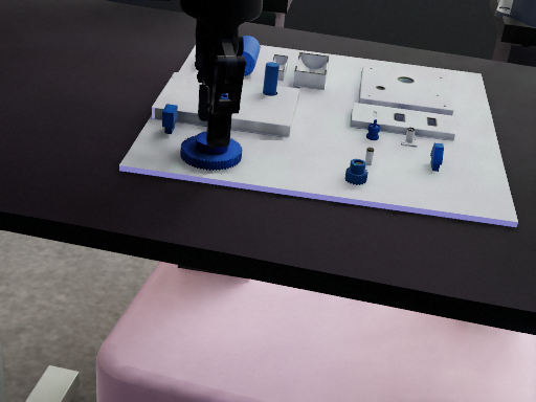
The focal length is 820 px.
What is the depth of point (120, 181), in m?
0.787
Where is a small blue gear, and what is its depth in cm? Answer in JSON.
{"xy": [352, 175], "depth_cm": 80.3}
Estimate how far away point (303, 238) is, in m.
0.730
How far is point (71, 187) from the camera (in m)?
0.769
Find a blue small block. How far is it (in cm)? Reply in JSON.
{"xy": [169, 109], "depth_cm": 85.9}
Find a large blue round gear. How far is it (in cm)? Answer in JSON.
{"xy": [201, 152], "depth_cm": 81.6}
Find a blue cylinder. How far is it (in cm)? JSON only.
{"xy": [271, 90], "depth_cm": 94.0}
